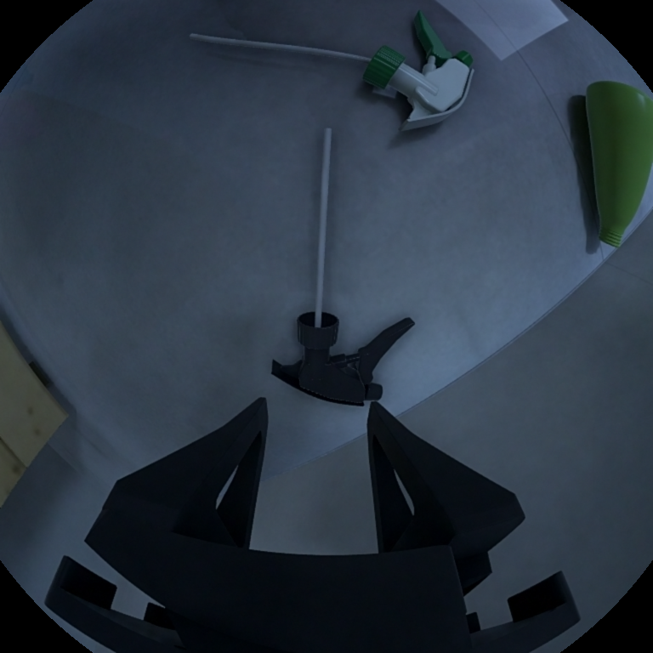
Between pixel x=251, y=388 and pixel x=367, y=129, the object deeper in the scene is pixel x=251, y=388.
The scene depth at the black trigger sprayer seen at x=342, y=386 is 0.202 m.
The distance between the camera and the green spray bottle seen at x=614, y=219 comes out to 0.127 m.
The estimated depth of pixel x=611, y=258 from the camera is 0.165 m.
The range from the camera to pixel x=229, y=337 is 0.207 m.
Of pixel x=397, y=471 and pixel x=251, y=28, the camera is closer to pixel x=397, y=471.
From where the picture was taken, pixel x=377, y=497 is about 0.090 m away.
